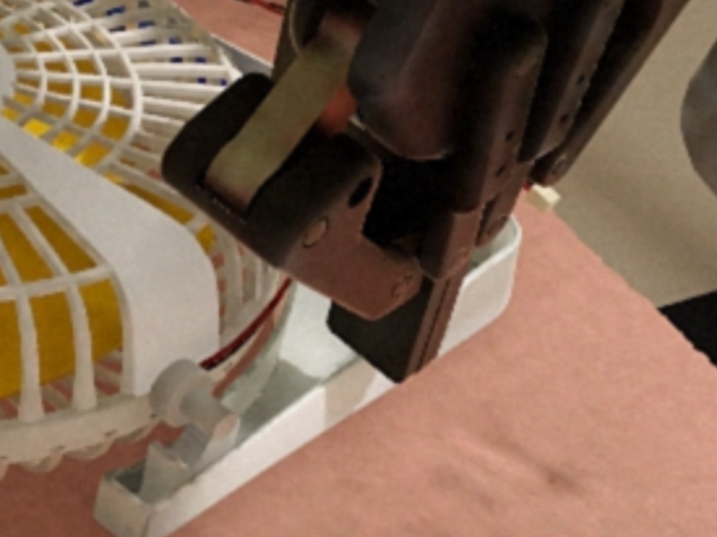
Question: What's the depth of the white fan @ (53,235) in this frame? Use millimetres. Reply in plain English.
Answer: The depth is 339 millimeters.

Question: What's the depth of the point at (449,298) in this frame? Use millimetres. Reply in plain English.
Answer: The depth is 339 millimeters.

Question: What's the depth of the point at (452,467) in this frame? Use millimetres. Reply in plain English.
Answer: The depth is 361 millimeters.

Question: What's the depth of the point at (374,162) in this frame? Use millimetres. Reply in plain English.
Answer: The depth is 260 millimeters.

